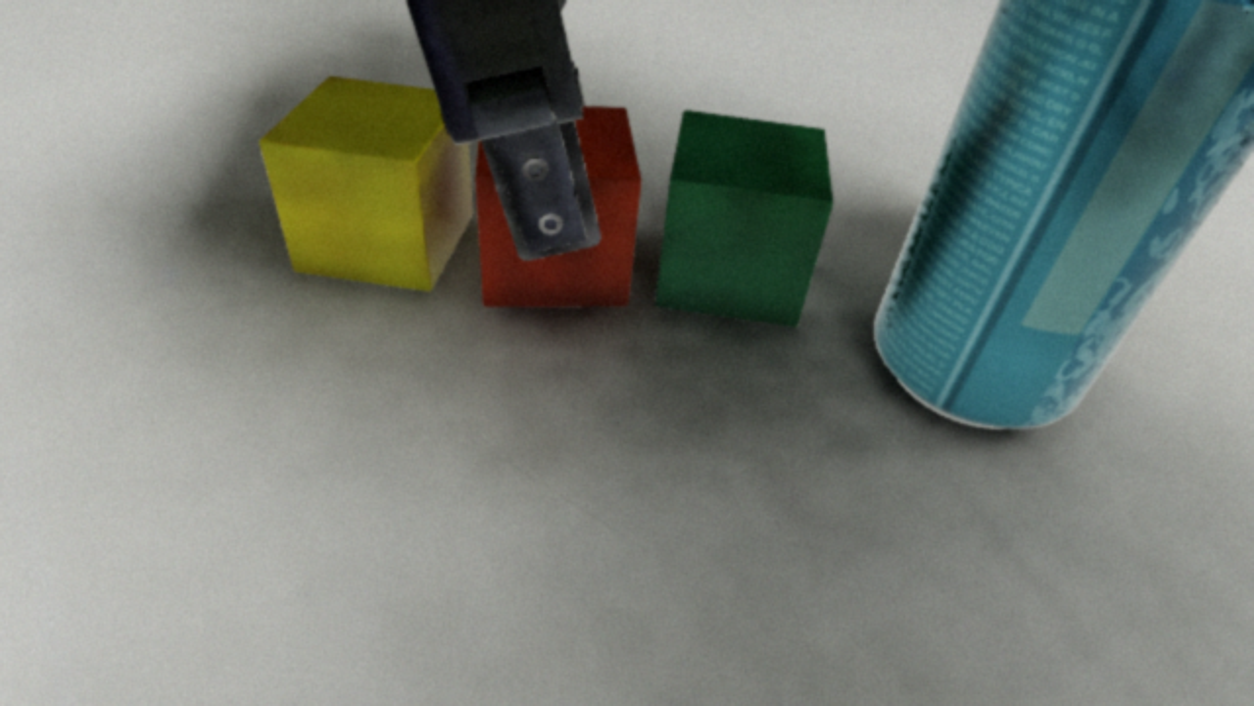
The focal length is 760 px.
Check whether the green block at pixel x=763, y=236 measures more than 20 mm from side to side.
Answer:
yes
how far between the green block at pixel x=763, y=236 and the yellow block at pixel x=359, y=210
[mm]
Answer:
126
